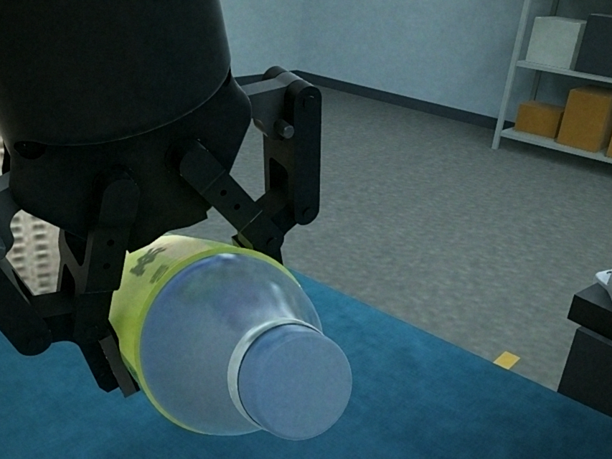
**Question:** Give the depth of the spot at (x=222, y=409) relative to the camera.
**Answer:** 18.6 cm

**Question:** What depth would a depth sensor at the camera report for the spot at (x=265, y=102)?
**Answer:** 23.2 cm

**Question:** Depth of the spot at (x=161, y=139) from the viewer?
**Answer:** 20.9 cm

